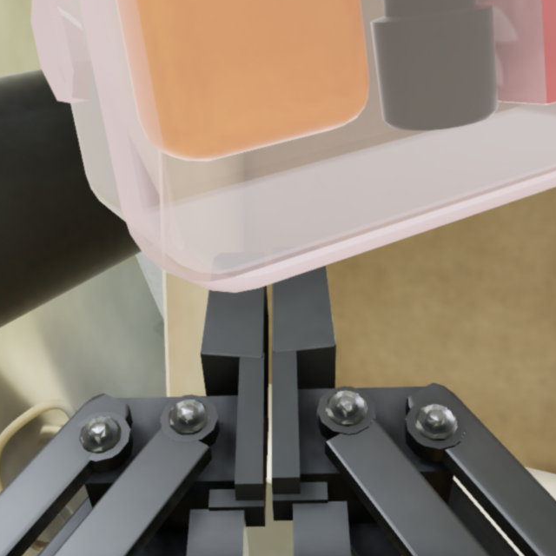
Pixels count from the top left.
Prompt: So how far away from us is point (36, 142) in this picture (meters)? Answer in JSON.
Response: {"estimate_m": 0.410}

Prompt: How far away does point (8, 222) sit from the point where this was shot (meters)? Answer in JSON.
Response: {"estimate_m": 0.384}

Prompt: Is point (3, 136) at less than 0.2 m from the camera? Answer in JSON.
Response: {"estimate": false}

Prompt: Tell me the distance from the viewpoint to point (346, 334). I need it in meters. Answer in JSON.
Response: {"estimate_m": 0.350}

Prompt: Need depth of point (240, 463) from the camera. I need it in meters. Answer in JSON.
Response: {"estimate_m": 0.093}

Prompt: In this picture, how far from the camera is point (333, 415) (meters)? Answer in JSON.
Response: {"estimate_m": 0.096}

